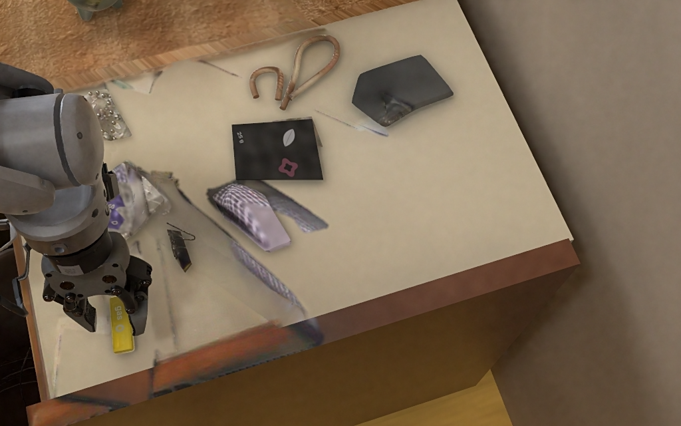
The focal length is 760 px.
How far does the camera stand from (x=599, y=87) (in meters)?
0.761

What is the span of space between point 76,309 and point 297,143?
1.011 ft

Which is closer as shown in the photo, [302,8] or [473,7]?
[302,8]

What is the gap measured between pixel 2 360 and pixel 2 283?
312mm

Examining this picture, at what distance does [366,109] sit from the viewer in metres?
0.898

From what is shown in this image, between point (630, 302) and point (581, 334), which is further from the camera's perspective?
point (581, 334)

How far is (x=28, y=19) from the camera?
95.9 centimetres

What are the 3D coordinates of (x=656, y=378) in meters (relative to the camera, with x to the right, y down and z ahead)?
(0.342, 0.179, 0.822)

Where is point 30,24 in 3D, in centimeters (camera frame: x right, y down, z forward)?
(-39.0, -23.7, 95.6)

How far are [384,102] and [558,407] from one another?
583mm

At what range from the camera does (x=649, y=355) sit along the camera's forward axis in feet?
2.702

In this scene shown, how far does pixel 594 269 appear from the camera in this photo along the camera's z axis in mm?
897

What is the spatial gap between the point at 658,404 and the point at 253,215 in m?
0.492

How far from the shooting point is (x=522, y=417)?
4.575 feet

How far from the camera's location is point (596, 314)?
36.59 inches

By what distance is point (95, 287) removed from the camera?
71.2 centimetres

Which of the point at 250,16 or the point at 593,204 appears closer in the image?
the point at 593,204
